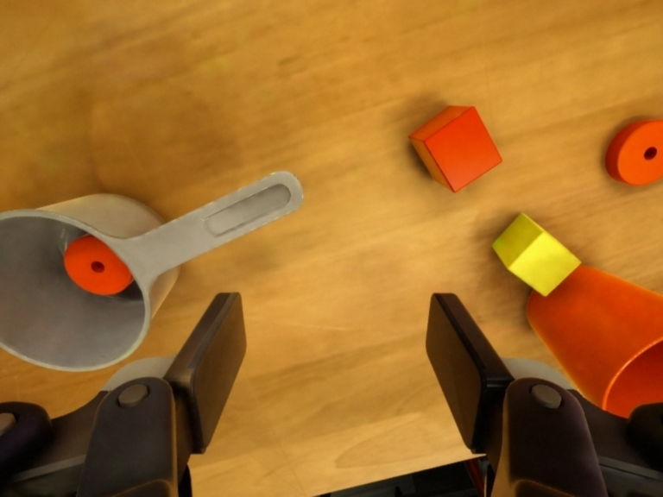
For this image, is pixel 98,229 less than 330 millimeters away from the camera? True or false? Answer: True
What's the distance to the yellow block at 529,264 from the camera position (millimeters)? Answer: 200 millimeters
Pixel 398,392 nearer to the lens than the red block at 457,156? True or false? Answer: False
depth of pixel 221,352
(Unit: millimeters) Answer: 85 millimeters
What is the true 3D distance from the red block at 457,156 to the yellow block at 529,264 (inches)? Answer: 3.2 inches
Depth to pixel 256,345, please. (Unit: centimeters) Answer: 24.7 centimeters
